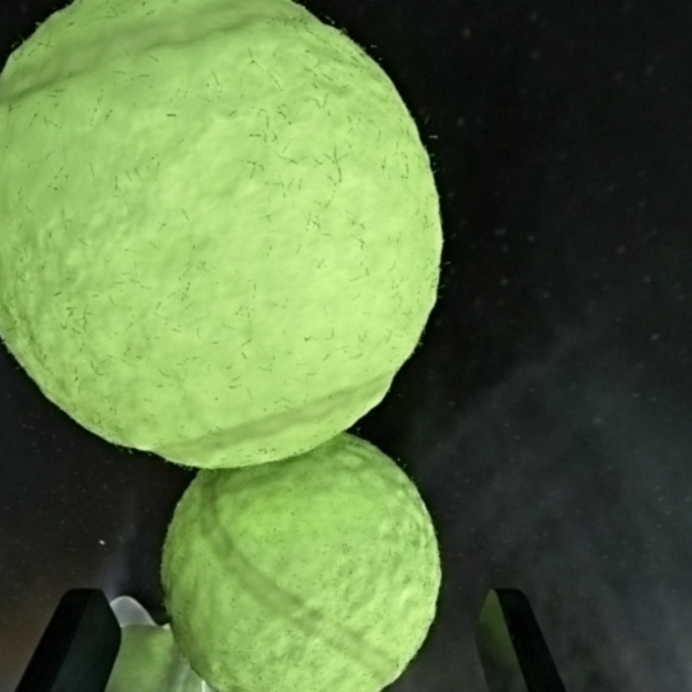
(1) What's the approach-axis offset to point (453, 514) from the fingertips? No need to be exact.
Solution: Approx. 3 centimeters.
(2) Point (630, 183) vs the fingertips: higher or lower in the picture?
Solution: Higher.
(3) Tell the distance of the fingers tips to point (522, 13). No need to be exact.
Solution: Approx. 12 centimeters.
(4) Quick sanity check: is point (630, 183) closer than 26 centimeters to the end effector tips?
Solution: Yes.
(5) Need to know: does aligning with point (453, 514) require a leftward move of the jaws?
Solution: No.
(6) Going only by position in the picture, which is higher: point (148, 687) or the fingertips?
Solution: The fingertips.
